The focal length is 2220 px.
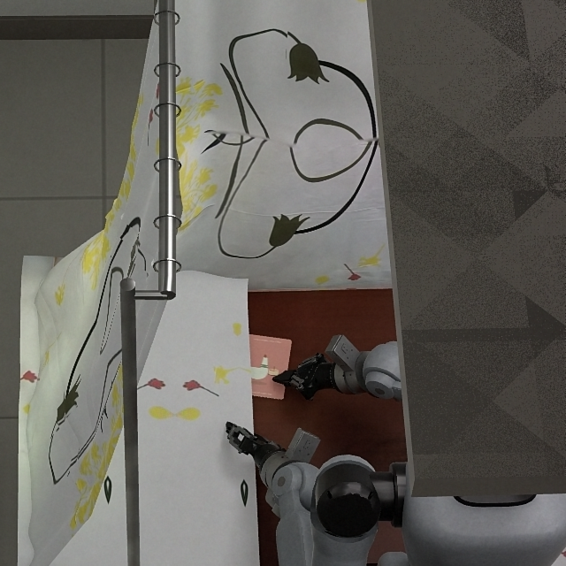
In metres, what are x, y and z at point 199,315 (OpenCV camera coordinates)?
(-0.160, 0.062, 4.262)

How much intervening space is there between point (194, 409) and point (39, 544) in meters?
0.415

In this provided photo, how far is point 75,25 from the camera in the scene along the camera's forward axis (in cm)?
556.1

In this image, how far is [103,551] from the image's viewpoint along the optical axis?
13.021ft

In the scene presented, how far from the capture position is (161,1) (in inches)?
134.04

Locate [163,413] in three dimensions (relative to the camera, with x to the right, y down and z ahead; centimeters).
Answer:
(-22.3, 24.3, 413.8)

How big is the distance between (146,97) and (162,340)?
75.3 cm

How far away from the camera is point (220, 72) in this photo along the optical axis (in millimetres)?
3782

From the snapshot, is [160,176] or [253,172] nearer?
[160,176]

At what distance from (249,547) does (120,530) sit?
23.6 centimetres

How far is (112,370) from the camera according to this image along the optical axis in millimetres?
3670

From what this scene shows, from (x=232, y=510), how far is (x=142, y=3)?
1853 millimetres

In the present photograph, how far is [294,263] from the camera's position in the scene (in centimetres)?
428.0

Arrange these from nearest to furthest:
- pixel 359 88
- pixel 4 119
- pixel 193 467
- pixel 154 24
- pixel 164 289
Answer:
pixel 164 289
pixel 154 24
pixel 359 88
pixel 193 467
pixel 4 119

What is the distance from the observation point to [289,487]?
384.1cm

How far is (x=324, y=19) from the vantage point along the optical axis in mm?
3655

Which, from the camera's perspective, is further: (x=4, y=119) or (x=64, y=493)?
(x=4, y=119)

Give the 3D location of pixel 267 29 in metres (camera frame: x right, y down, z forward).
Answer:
(-0.026, -0.418, 3.673)

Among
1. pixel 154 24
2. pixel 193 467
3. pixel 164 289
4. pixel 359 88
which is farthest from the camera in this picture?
pixel 193 467

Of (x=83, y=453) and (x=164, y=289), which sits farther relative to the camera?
(x=83, y=453)

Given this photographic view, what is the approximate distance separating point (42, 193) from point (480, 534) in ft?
7.283

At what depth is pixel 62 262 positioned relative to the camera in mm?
4164

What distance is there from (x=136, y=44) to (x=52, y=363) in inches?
68.29
